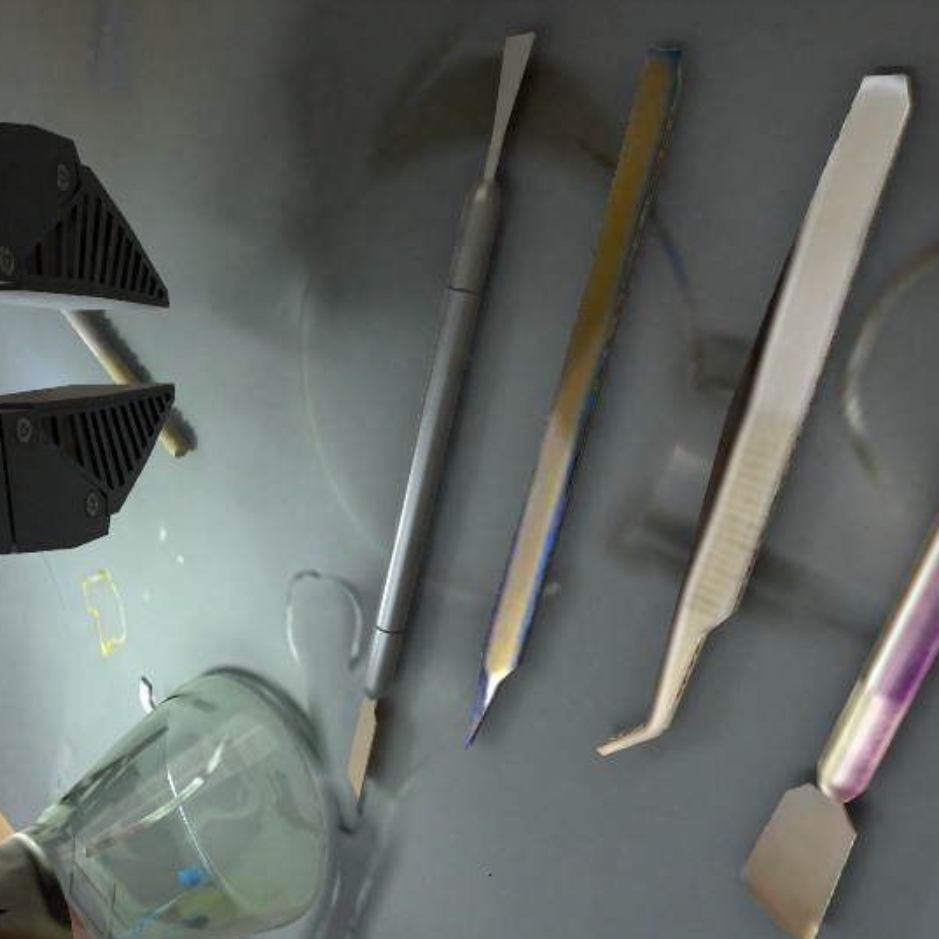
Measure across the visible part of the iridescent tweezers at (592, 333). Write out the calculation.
Actual span ≈ 13.6 cm
Endpoints: (487, 714), (671, 51)
Apparent span = sqrt((671 - 487)^2 + (714 - 51)^2) = 688 px
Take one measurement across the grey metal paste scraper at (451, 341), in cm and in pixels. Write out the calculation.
Actual span ≈ 18.0 cm
Endpoints: (352, 785), (521, 35)
Apparent span = sqrt((521 - 352)^2 + (785 - 35)^2) = 769 px
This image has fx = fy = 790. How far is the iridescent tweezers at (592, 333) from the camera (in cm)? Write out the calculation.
Distance from the camera = focal length * actual span / apparent span = 790 * 13.6 / 688 = 15.6 cm
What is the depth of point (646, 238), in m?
0.145
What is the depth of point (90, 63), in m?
0.252
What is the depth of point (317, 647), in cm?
22.3
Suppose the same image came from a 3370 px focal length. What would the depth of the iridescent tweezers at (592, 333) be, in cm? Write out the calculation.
Distance from the camera = focal length * actual span / apparent span = 3370 * 13.6 / 688 = 66.6 cm
